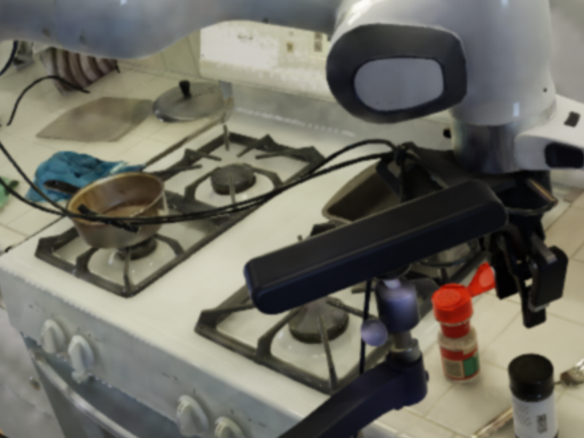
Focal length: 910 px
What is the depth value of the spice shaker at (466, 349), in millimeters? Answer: around 1010 mm
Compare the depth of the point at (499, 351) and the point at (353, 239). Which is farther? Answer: the point at (499, 351)
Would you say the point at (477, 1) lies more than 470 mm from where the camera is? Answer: yes
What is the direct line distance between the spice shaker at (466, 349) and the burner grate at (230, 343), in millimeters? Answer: around 328 mm
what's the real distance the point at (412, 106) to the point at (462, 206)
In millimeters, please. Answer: around 150 mm
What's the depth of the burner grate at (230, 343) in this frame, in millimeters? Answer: around 1188 mm
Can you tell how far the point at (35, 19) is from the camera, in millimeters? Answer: around 715 mm
